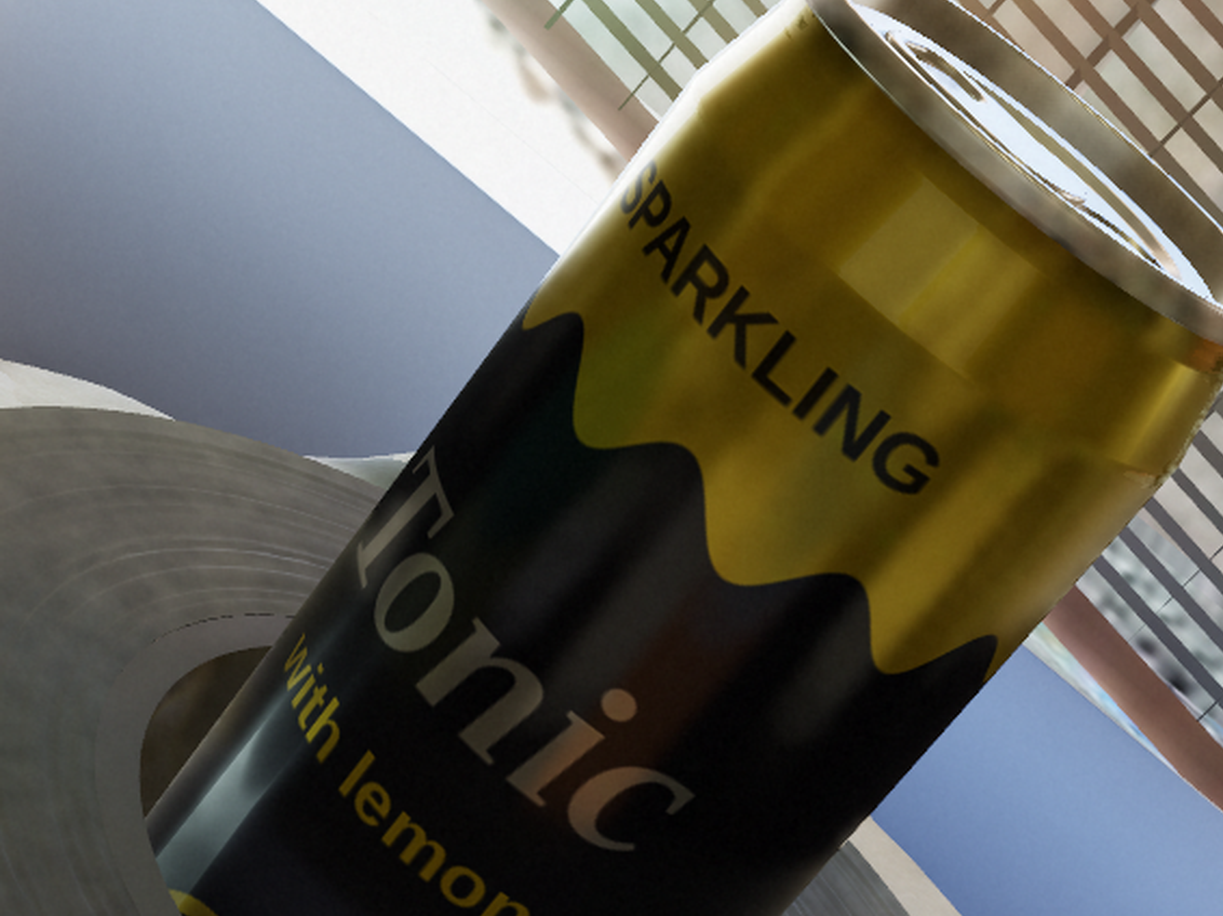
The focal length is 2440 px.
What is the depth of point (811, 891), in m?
0.300
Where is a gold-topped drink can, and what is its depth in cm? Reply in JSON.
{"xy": [915, 238], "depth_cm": 19.8}
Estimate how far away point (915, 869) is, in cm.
43.9
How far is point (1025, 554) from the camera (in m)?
0.212
